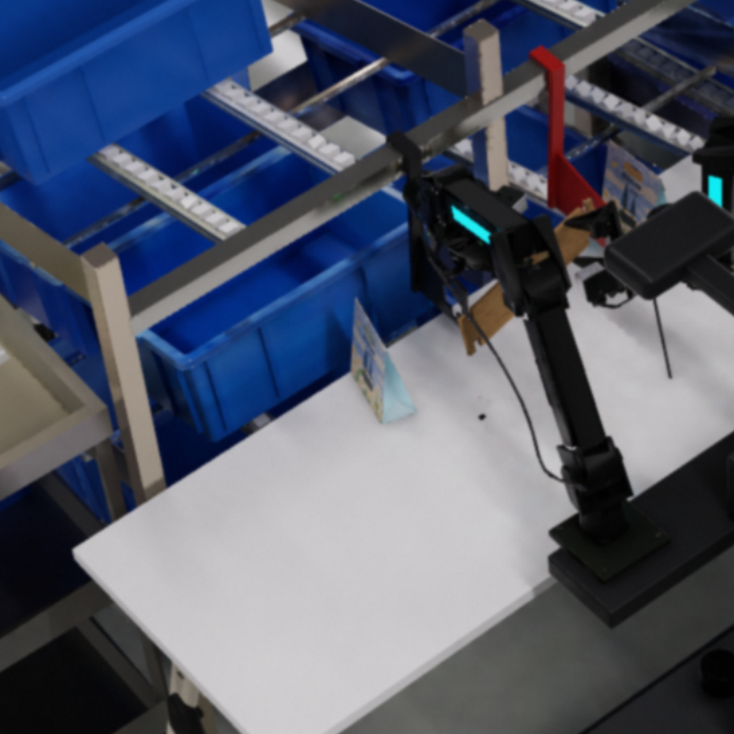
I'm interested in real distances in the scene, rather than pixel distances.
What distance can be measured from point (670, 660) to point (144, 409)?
121.3 cm

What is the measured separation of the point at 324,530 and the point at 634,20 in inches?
35.49

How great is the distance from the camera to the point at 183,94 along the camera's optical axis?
178.50 inches

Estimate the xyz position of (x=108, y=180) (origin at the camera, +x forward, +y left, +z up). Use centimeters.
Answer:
(505.7, 43.8, 31.6)

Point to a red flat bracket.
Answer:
[561,191]

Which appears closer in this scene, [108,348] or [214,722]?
[108,348]

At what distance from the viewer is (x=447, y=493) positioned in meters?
4.332

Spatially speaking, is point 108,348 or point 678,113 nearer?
point 108,348

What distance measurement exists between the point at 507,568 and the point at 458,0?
4.813ft

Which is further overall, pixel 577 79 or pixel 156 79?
pixel 577 79

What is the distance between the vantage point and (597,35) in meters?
4.454

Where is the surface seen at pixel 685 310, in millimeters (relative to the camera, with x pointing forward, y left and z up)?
(4536, -483, 86)

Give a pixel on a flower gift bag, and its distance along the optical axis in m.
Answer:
(388, 404), 4.412 m

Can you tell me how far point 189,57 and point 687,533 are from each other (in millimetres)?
1078

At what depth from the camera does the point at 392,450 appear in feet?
14.424

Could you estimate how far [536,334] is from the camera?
397.6 centimetres

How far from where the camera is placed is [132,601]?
424.5 centimetres

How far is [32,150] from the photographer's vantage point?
441.7 centimetres

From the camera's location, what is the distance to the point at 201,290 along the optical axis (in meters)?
4.196
